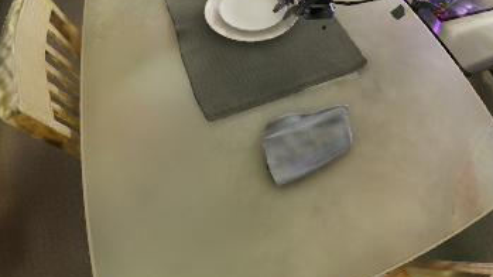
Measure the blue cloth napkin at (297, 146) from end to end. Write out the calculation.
Real span ~ 12.8 cm
Edge pixels: (265, 152), (351, 137)
Apparent span = sqrt((351 - 265)**2 + (152 - 137)**2) = 87 px
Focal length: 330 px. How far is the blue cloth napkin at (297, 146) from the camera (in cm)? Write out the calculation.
Distance = focal length * real span / apparent span = 330 * 12.8 / 87 = 48.6 cm
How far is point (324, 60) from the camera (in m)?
0.599
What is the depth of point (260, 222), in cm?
44.5
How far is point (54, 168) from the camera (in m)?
1.352
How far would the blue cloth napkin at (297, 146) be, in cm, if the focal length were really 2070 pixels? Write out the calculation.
Distance = focal length * real span / apparent span = 2070 * 12.8 / 87 = 304.6 cm
